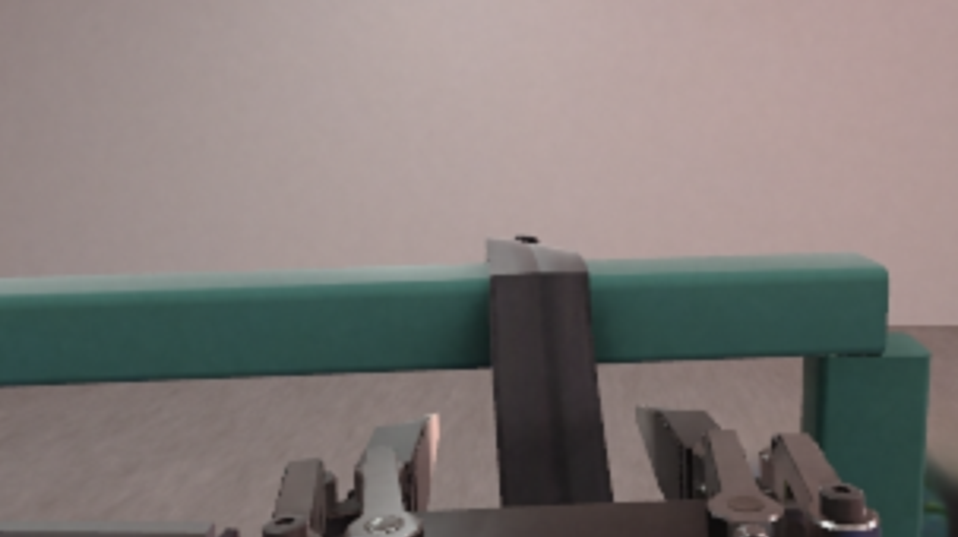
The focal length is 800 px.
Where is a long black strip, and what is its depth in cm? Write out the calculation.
Location: (554, 352)
Edges: (493, 373), (597, 367)
Size in the image = √((597 - 493)² + (373 - 367)²) = 104 px
True size ≈ 3.1 cm
Distance from the camera = focal length · true size / size in the image = 800 · 3.1 / 104 = 23.8 cm
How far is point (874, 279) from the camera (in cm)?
25.7
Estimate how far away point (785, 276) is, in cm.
25.6
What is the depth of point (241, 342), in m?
0.247
